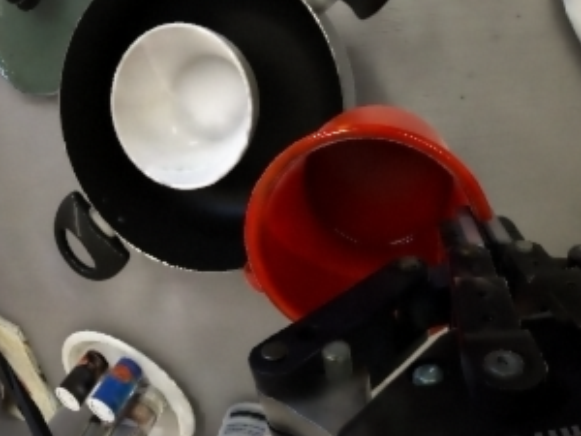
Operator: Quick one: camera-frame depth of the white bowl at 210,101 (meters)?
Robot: 0.391 metres.
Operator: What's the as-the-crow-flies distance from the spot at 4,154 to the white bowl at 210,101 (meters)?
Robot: 0.338 metres.
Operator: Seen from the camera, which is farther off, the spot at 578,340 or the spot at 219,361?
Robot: The spot at 219,361.
